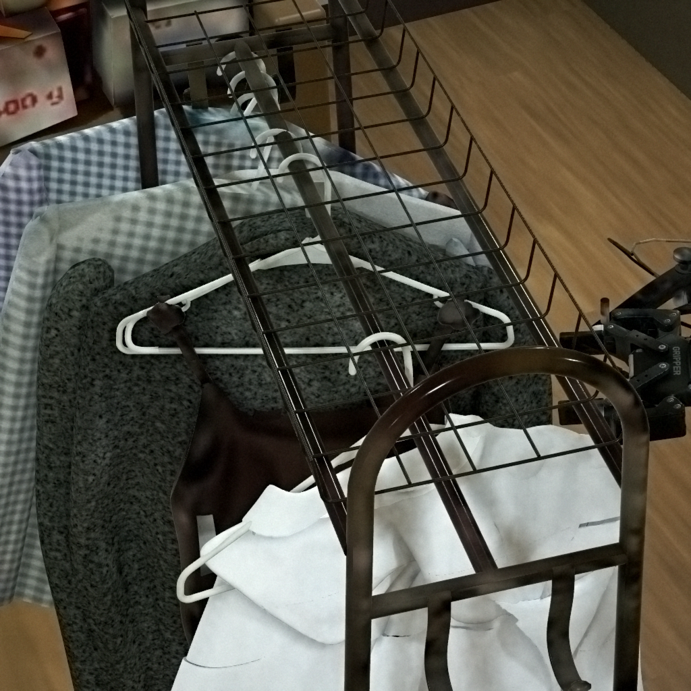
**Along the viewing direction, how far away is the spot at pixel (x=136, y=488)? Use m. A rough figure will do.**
approx. 2.3 m

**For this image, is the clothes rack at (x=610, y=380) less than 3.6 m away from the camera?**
yes

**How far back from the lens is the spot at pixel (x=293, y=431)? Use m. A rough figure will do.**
approx. 2.2 m

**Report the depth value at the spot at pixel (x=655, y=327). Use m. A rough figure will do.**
approx. 1.8 m

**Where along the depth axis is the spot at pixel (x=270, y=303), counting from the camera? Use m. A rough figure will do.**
approx. 2.1 m

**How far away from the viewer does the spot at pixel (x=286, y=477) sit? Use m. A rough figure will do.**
approx. 2.2 m

